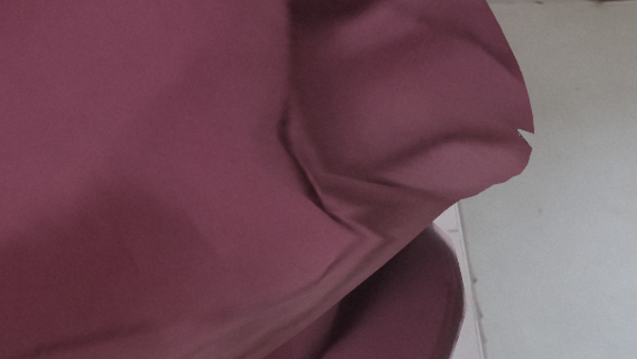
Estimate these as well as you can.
How far away does pixel (50, 74) sit from the point where this was shot? Use cm.
Around 19.8 cm.
What distance is pixel (430, 200) from the camera at? Use cm.
26.1 cm, roughly.
Which is farther from the spot the photo was taken from, pixel (317, 16) or pixel (324, 248)?
Pixel (324, 248), I'd say.
In terms of depth, which comes first from the camera: pixel (192, 46) or pixel (260, 266)?
Pixel (192, 46), it seems.
